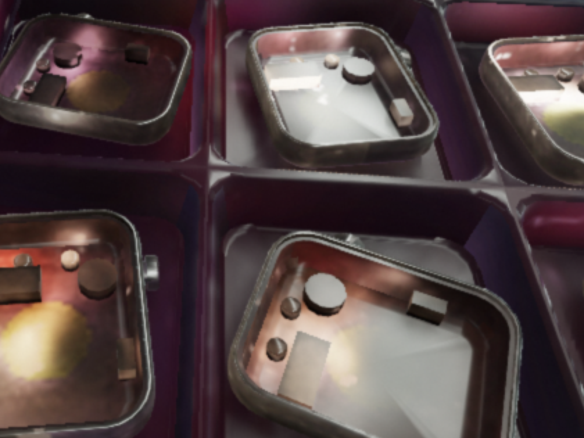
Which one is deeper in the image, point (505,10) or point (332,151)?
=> That would be point (505,10).
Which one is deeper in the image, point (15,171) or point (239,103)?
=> That would be point (239,103).
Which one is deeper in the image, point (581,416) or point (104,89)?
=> That would be point (104,89).
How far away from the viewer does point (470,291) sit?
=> It's roughly 14.3 cm from the lens.
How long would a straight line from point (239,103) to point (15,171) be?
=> My estimate is 6.2 cm.
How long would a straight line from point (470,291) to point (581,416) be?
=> The distance is about 2.6 cm.
